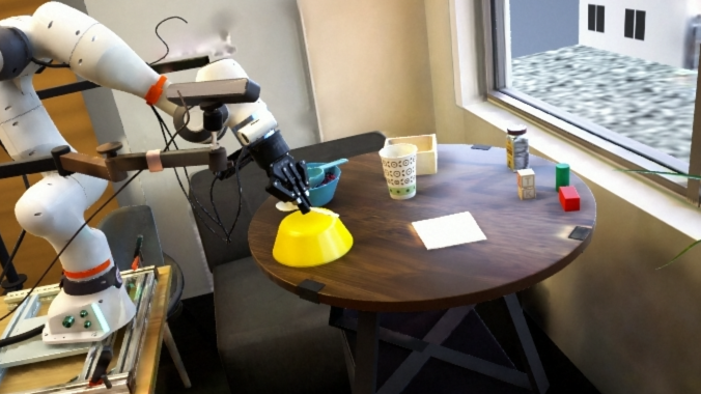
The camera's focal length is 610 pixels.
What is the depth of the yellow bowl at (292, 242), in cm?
127.5
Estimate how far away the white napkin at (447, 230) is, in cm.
128.3
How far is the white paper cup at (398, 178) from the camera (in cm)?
146.0
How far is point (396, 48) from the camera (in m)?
2.951
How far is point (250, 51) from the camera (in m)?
2.836
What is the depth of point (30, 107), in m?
1.265
